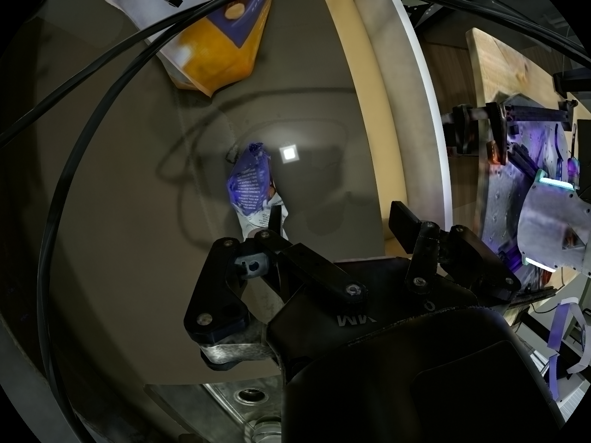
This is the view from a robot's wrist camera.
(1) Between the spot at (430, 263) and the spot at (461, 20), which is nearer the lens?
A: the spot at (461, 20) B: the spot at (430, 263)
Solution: B
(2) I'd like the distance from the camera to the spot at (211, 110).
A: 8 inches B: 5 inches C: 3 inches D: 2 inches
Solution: A
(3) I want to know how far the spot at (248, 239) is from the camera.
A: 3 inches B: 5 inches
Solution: B
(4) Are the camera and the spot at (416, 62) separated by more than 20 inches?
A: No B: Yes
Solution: A
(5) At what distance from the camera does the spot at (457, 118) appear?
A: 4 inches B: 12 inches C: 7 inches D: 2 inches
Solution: B
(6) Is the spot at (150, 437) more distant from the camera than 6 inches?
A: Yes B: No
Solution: A
